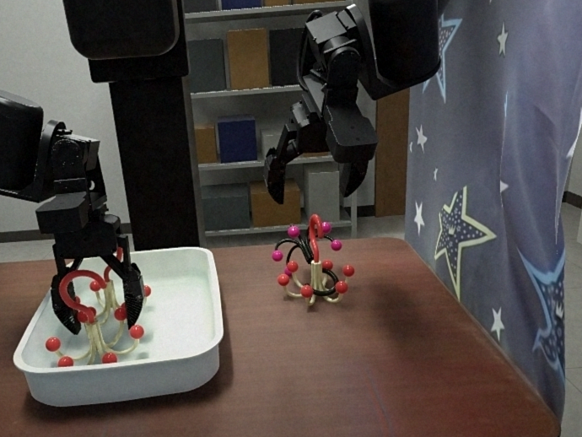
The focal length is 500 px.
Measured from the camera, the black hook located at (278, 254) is 85.9 cm away.
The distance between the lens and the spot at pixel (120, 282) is 86.8 cm.
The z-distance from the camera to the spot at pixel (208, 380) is 59.2 cm.
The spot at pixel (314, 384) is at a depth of 60.4 cm.
